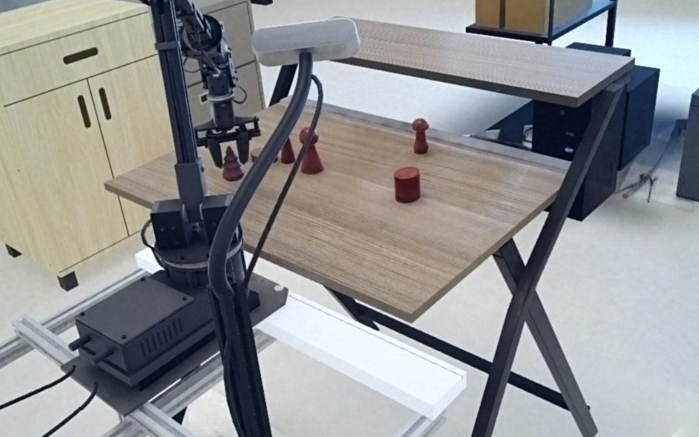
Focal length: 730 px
- Is the point at (169, 294) nearer to the camera than the point at (495, 374), or the other way round?
= point at (169, 294)
- Camera-wise, the point at (282, 75) or the red cylinder at pixel (402, 176), which is closer?
= red cylinder at pixel (402, 176)
- Seen from the camera, which is farther off, the point at (339, 217) or the point at (156, 226)?
= point at (339, 217)
- What's the depth of the point at (510, 81) in this frame (centimeters)? Round it.
= 110
- From the camera, how far is the point at (114, 387) (centimeters)? Round it.
= 77
